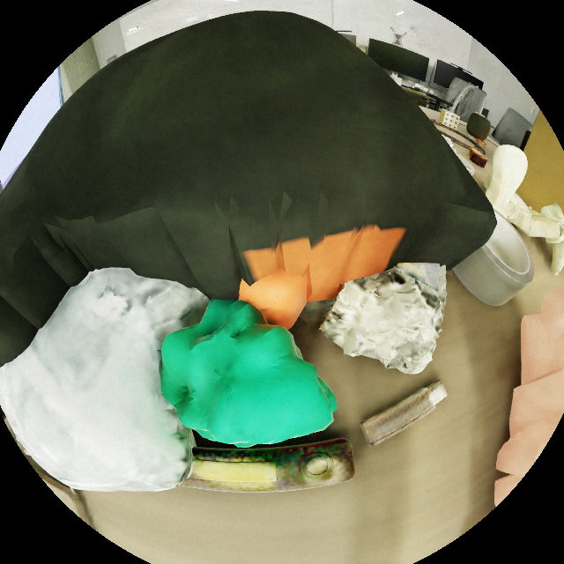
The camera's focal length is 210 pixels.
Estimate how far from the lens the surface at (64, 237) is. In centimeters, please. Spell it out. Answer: five centimetres
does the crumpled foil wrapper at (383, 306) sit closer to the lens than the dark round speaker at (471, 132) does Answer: yes
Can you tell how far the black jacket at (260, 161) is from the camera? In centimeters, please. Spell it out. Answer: six centimetres
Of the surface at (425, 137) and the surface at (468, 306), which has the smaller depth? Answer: the surface at (425, 137)
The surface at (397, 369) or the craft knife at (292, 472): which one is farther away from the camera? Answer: the surface at (397, 369)
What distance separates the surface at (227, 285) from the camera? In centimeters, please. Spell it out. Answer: nine centimetres
